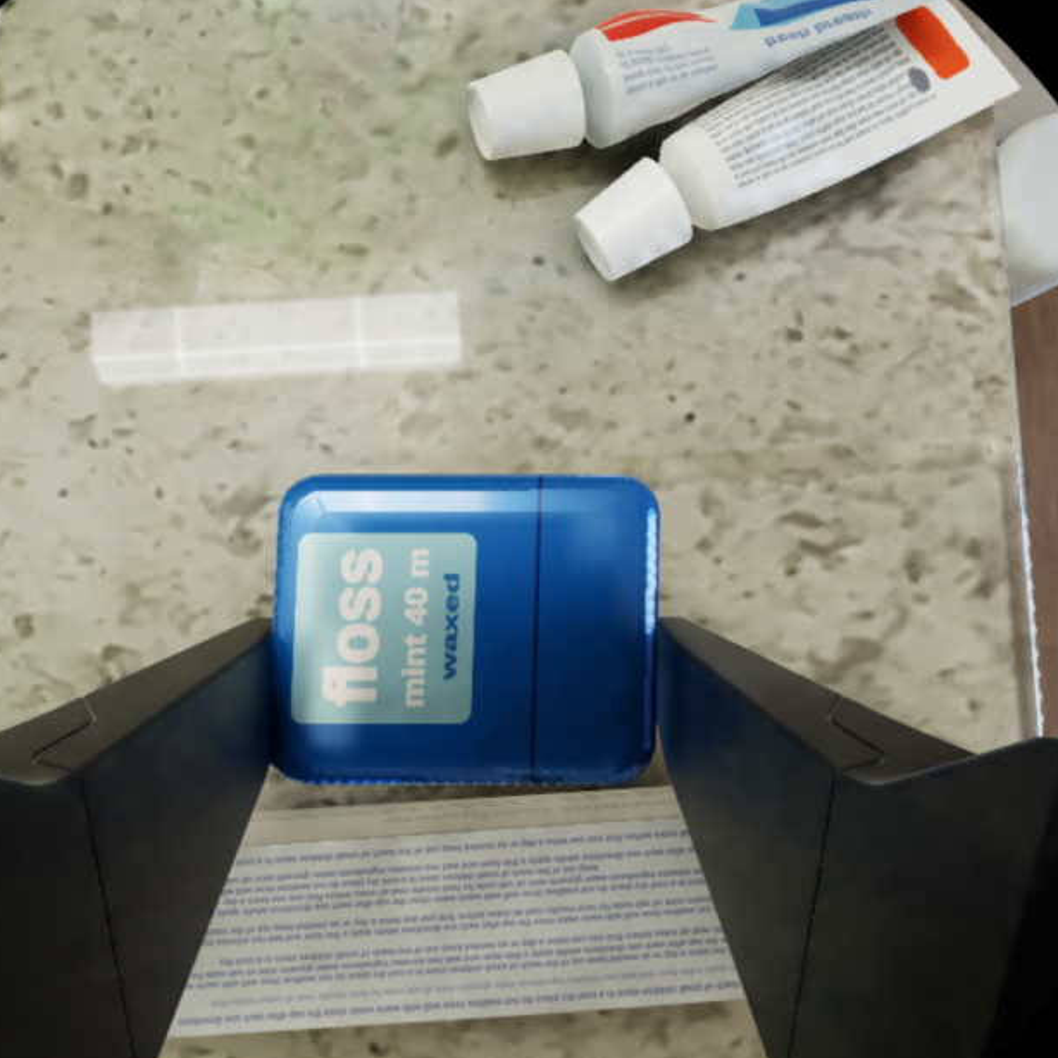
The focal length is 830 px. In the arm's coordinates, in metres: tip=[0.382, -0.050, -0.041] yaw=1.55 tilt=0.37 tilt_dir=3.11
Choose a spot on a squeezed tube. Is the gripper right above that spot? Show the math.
Squeezed tube: at (678, 71)
Where the gripper would land: (458, 650)
Gap right in the picture ≈ 0.043 m
Gap up in the picture ≈ 0.111 m
Picture right, in the arm's axes = (cos(yaw), sin(yaw)) = (cos(1.55), sin(1.55)) = (0.021, 1.000)
Picture up, in the arm's axes = (-sin(yaw), cos(yaw)) = (-1.000, 0.021)
Move = gap right × picture right + gap up × picture up = 0.043 × (0.021, 1.000) + 0.111 × (-1.000, 0.021) = (-0.110, 0.045) m
Goal = tip + move = (0.382, -0.050) + (-0.110, 0.045) = (0.272, -0.005) m
Length of the move = √((-0.110)² + 0.045²) = 0.119 m
Lined up (within 0.02 m)? 0.119 ≥ 0.02, so no
